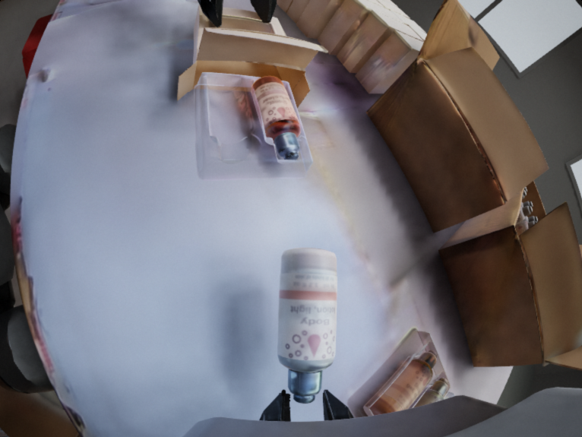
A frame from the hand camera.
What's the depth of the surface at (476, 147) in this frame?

7.0 inches

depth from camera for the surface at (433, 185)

9.2 inches

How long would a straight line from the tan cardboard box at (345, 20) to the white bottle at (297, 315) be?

13.1 inches

